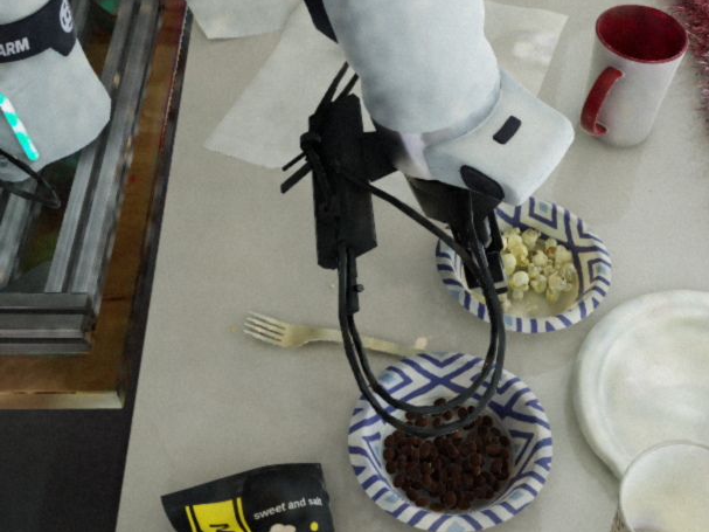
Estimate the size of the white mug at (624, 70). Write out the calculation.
True span ≈ 13.8 cm
Edge pixels: (594, 137), (653, 8)
Span in pixels = √((653 − 594)² + (137 − 8)²) = 142 px
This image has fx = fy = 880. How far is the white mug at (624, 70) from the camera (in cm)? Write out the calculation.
Depth = focal length × true span ÷ span in pixels = 880 × 13.8 ÷ 142 = 85.5 cm
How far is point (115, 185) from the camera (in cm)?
84.5
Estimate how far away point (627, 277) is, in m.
0.79
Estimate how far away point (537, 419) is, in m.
0.66
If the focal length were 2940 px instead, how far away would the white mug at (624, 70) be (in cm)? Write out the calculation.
Depth = focal length × true span ÷ span in pixels = 2940 × 13.8 ÷ 142 = 285.7 cm
